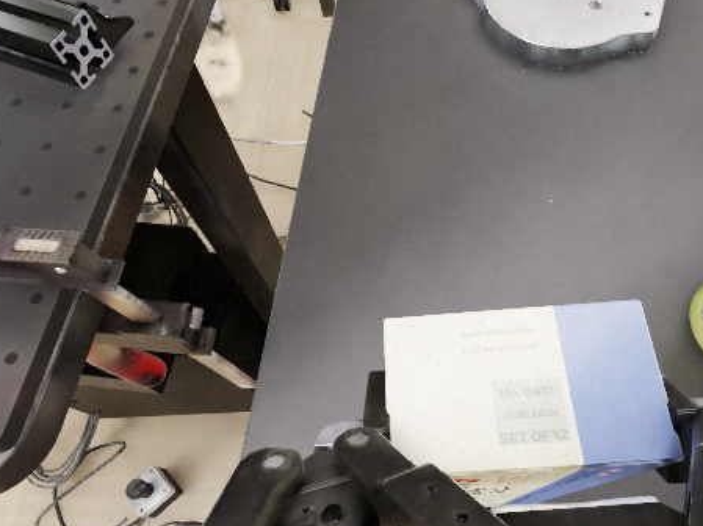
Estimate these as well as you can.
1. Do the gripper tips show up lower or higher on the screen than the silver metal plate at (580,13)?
lower
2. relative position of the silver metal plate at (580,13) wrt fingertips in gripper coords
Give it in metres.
right 0.136 meters, then up 0.190 meters, then forward 0.376 meters
